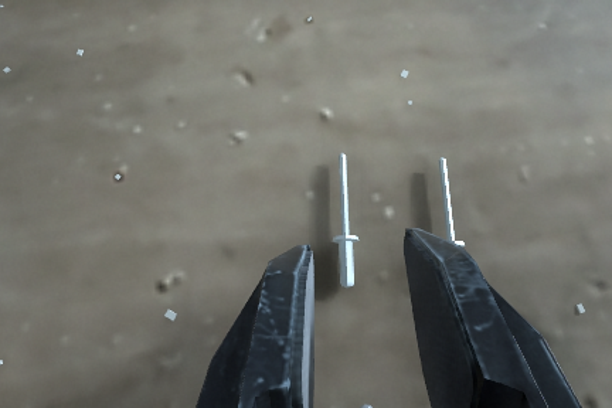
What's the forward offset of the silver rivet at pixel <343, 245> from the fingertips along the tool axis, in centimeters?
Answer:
0.7
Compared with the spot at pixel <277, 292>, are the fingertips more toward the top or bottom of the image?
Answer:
top
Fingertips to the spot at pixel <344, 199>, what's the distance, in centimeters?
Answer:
1.9
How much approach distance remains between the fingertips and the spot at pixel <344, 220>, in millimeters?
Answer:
13
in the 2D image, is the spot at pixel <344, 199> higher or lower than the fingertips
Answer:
higher
